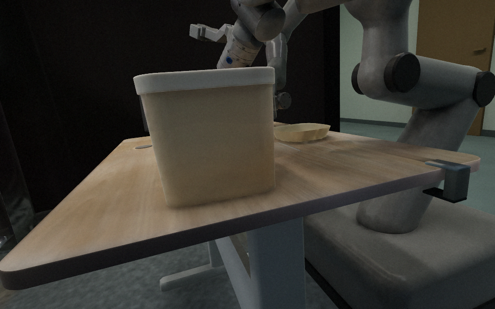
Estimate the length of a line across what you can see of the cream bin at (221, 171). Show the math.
Real size ≈ 13.7 cm
Opposite edges: (158, 170), (274, 149)
Apparent size = √((274 − 158)² + (170 − 149)²) = 118 px
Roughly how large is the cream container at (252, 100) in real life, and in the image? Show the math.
Real size ≈ 14.6 cm
Opposite edges: (141, 112), (275, 102)
Apparent size = √((275 − 141)² + (112 − 102)²) = 134 px
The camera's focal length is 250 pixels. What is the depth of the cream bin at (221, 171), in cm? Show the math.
Distance from the camera = focal length × real size ÷ apparent size = 250 × 13.7 ÷ 118 = 29.0 cm
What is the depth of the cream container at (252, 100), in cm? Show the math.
Distance from the camera = focal length × real size ÷ apparent size = 250 × 14.6 ÷ 134 = 27.2 cm
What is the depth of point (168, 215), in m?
0.272
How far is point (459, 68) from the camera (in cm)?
74.8
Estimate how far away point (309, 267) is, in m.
0.919
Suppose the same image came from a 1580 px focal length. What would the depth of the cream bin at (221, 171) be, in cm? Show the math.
Distance from the camera = focal length × real size ÷ apparent size = 1580 × 13.7 ÷ 118 = 183.4 cm
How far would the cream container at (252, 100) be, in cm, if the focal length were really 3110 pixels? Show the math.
Distance from the camera = focal length × real size ÷ apparent size = 3110 × 14.6 ÷ 134 = 338.9 cm
